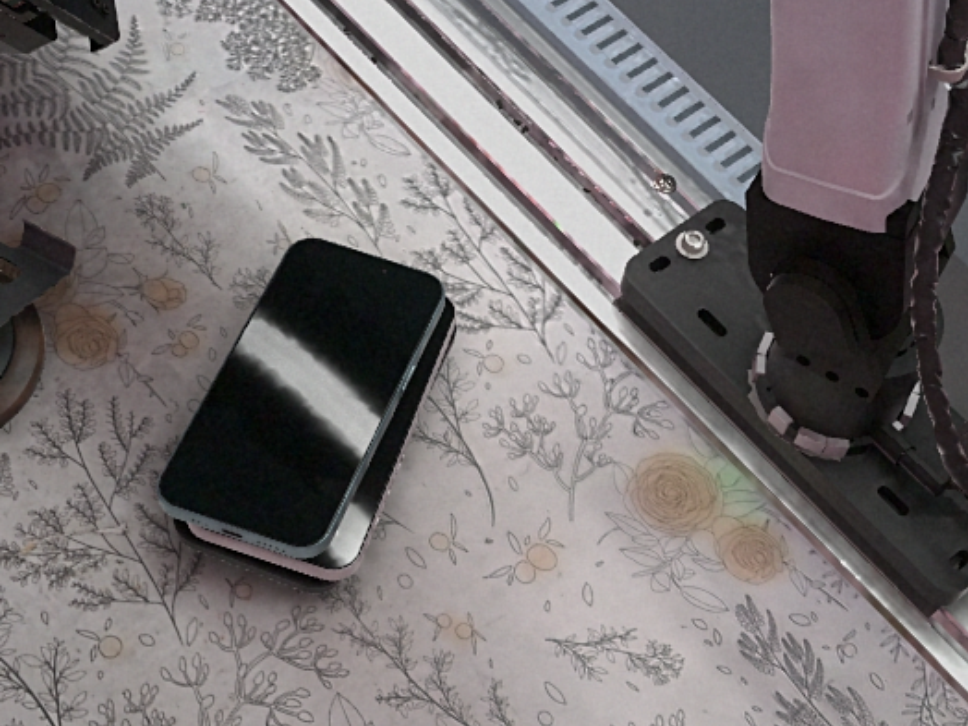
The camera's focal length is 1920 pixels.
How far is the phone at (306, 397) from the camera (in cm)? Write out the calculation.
Real size: about 7.3 cm
Edges: (225, 358), (382, 434)
Size in the image = sqrt((382 - 225)^2 + (434 - 358)^2) = 174 px
Distance = focal length * real size / size in the image = 1920 * 7.3 / 174 = 80.6 cm
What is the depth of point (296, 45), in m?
0.906
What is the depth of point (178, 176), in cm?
85.6
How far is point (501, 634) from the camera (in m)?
0.763
